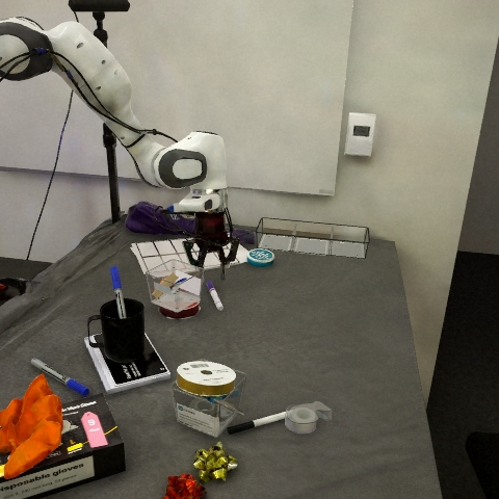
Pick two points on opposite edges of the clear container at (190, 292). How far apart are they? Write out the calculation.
Real size ≈ 13.5 cm
Edges: (145, 275), (200, 294)
Size in pixels = √((200 - 145)² + (294 - 275)²) = 58 px
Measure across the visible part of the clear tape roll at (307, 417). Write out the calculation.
Real size ≈ 8.7 cm
Edges: (284, 421), (331, 414)
Size in pixels = √((331 - 284)² + (421 - 414)²) = 48 px
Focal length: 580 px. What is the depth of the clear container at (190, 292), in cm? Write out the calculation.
Depth = focal length × real size / size in pixels = 580 × 13.5 / 58 = 135.0 cm
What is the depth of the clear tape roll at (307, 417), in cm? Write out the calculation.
Depth = focal length × real size / size in pixels = 580 × 8.7 / 48 = 105.1 cm
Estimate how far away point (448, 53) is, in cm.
159.4
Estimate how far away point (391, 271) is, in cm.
161.0
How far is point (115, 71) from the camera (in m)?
1.171
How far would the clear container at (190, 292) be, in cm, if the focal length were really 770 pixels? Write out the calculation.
Depth = focal length × real size / size in pixels = 770 × 13.5 / 58 = 179.2 cm
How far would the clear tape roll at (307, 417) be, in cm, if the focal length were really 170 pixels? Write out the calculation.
Depth = focal length × real size / size in pixels = 170 × 8.7 / 48 = 30.8 cm
